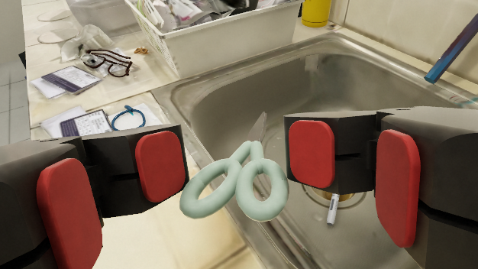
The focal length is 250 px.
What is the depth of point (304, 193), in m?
0.429
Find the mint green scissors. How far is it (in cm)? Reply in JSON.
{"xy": [198, 209], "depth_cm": 12.9}
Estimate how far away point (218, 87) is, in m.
0.412
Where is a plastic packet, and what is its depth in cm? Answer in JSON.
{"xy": [193, 8], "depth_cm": 38.3}
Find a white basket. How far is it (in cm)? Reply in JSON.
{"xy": [253, 34], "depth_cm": 43.3}
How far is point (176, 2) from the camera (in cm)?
38.8
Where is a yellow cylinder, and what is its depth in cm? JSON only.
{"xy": [319, 14], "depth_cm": 53.2}
